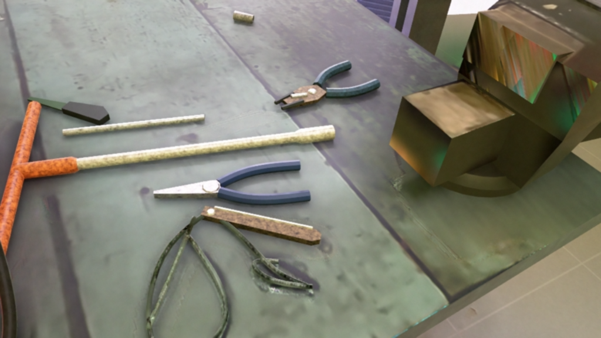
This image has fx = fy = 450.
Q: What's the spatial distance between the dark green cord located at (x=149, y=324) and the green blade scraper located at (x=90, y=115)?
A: 24.7 centimeters.
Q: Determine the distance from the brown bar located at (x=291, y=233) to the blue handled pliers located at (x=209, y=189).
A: 8.3 centimeters.
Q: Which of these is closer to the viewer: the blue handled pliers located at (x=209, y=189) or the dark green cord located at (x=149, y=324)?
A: The dark green cord.
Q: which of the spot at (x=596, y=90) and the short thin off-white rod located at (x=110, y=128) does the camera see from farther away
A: The short thin off-white rod located at (x=110, y=128).
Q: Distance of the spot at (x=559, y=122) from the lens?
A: 35.2 centimeters.
